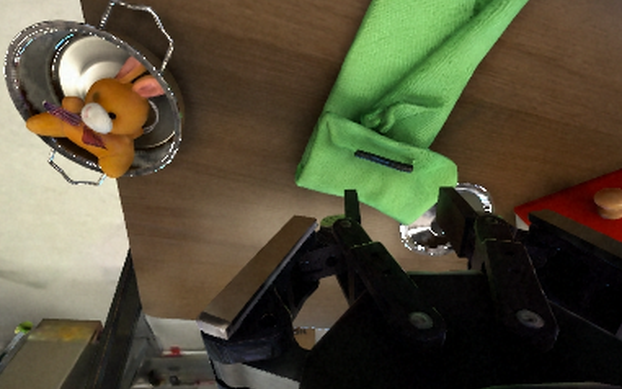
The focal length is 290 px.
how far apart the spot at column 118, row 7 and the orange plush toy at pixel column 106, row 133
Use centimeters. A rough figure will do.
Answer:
approximately 8 cm
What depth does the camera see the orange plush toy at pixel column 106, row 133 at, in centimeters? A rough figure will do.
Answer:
approximately 21 cm
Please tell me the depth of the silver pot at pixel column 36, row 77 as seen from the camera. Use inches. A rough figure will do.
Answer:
approximately 8 in
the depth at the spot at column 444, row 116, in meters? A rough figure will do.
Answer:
approximately 0.21 m
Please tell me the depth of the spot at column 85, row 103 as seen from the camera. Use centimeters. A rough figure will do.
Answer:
approximately 20 cm
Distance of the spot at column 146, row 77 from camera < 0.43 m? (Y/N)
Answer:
Y
